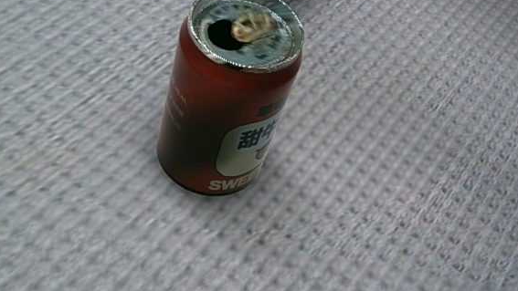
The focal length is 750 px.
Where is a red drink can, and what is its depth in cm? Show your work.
Pixel: (223, 74)
Edge pixels: (170, 72), (283, 109)
Span in the image = sqrt((283 - 170)^2 + (109 - 72)^2) = 119 px
Real span: about 5.0 cm
Depth = focal length * real span / span in the image = 750 * 5.0 / 119 = 31.5 cm
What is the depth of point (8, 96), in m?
0.360
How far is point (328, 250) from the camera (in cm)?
34.6
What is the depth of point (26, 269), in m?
0.305
